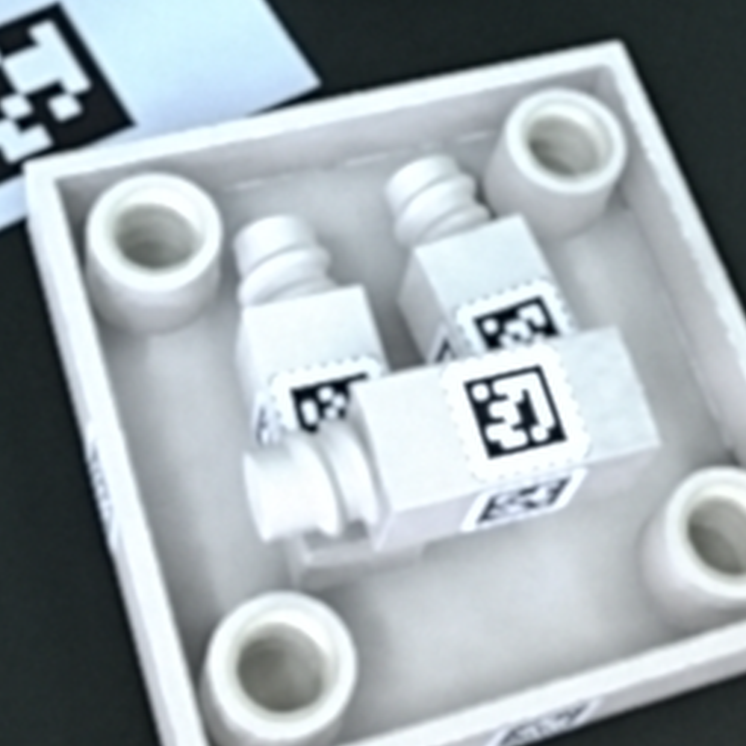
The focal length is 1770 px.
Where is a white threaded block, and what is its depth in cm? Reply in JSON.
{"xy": [411, 452], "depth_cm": 37.7}
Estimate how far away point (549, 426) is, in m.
0.385
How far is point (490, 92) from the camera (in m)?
0.472
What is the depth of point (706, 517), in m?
0.442
